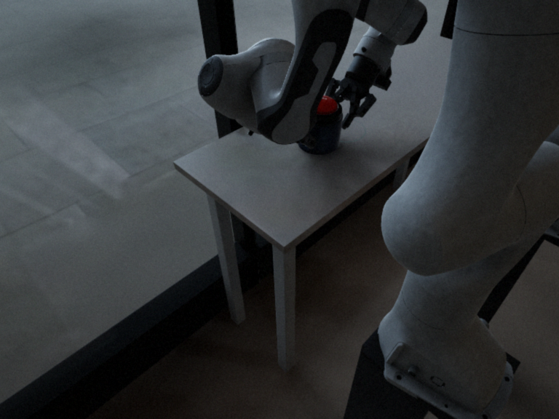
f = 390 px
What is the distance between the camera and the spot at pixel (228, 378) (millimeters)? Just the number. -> 1315
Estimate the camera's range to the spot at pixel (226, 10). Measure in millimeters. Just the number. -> 871
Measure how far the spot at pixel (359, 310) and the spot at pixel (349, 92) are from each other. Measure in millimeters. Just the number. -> 857
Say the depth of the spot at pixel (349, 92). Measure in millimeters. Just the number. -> 985
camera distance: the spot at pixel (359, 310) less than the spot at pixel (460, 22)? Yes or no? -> no
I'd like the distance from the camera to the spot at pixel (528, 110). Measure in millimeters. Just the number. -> 330
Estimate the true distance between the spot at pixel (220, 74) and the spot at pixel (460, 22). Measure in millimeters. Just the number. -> 399
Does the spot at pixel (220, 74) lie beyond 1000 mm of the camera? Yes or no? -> no
